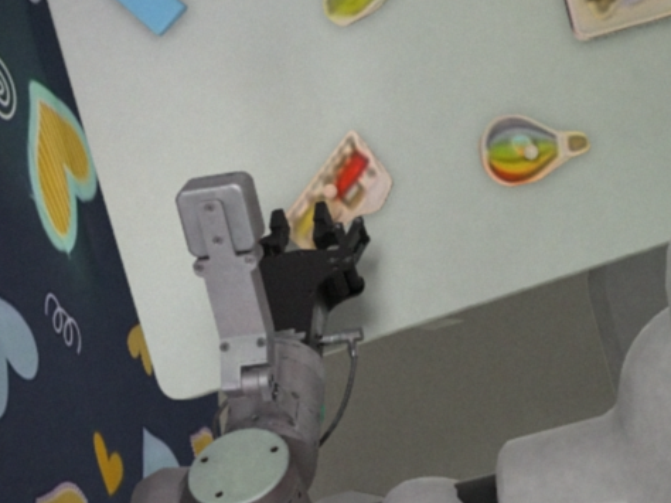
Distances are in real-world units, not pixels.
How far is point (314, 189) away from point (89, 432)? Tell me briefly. ~0.7 feet
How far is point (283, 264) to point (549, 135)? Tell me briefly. That's roughly 0.7 feet.
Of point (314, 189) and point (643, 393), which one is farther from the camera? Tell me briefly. That would be point (314, 189).
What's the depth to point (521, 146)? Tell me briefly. Depth: 4.4 feet.
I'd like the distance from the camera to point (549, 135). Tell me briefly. 4.4 feet or so.
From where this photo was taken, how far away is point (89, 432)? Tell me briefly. About 4.4 feet.
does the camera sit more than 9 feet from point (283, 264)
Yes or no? no
